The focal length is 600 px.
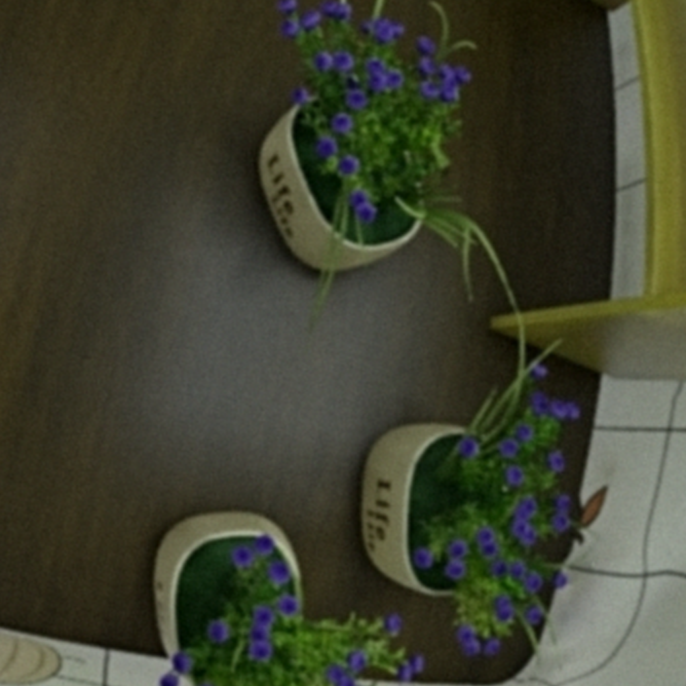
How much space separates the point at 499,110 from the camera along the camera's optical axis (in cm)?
50.0

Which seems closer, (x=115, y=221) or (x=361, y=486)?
(x=115, y=221)

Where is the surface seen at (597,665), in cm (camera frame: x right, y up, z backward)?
(21.1, -23.3, -39.7)

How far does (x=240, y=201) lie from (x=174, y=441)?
0.564ft

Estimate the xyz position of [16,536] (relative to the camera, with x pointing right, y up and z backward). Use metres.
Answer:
(-0.212, -0.125, -0.339)

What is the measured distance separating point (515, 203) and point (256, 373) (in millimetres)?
264

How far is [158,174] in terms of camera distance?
39.4 centimetres

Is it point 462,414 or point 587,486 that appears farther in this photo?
point 587,486

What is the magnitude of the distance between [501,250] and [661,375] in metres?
0.163

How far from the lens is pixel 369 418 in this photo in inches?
16.97

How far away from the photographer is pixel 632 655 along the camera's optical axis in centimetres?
37.0

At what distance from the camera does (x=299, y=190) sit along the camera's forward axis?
362mm

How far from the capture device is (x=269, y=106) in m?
0.427

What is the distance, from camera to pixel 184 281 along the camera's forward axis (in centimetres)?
39.4

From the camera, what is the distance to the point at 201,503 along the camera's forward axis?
384 millimetres

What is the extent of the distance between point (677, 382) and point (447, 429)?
22.4 centimetres

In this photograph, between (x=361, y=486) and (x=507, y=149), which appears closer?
(x=361, y=486)
